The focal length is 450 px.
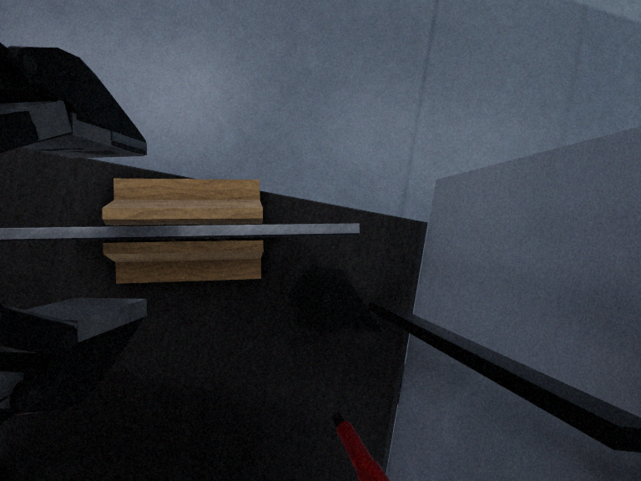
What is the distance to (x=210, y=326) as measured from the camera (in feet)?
1.192

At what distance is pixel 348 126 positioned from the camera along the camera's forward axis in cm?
125.9

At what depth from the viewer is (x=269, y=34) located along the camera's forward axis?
3.973 ft

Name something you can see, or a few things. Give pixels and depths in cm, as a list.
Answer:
- red screwdriver (367, 467): 15.7 cm
- plate (285, 228): 17.5 cm

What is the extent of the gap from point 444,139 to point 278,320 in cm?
108.7

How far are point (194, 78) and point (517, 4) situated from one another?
99.3 cm

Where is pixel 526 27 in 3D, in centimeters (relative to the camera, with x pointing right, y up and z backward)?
(62.8, 65.1, -136.0)

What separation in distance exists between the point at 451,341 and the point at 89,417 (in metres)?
0.284

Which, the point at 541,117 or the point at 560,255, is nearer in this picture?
the point at 560,255

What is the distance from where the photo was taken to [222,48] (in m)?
1.188

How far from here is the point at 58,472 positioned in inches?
13.53

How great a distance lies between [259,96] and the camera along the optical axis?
1210 mm

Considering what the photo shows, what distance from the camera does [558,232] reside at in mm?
241

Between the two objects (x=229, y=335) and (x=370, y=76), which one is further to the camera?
(x=370, y=76)

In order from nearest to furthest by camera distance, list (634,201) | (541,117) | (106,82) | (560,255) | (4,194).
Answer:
(634,201) → (560,255) → (4,194) → (106,82) → (541,117)

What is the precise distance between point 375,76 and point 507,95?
16.52 inches

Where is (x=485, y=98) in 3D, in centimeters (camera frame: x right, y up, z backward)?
(49.6, 42.8, -133.9)

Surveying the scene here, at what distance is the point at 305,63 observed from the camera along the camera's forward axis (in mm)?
1232
